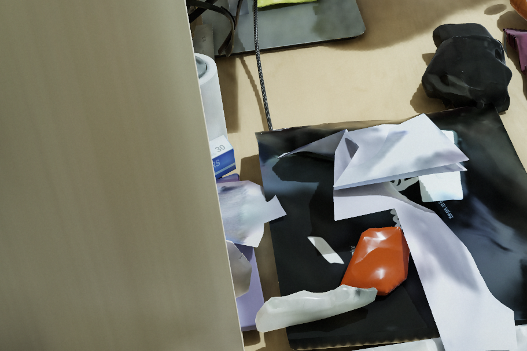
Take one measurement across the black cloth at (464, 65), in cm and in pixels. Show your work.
Real size ≈ 9.4 cm
Opposite edges: (429, 62), (511, 70)
Size in the image = √((511 - 429)² + (70 - 62)²) = 82 px
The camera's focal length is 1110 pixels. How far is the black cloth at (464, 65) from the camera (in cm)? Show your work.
Distance from the camera = focal length · real size / size in the image = 1110 · 9.4 / 82 = 127.2 cm
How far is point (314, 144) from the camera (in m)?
1.15
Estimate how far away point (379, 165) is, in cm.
107.9
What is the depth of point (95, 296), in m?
0.93
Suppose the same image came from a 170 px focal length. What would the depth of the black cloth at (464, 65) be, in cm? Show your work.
Distance from the camera = focal length · real size / size in the image = 170 · 9.4 / 82 = 19.5 cm
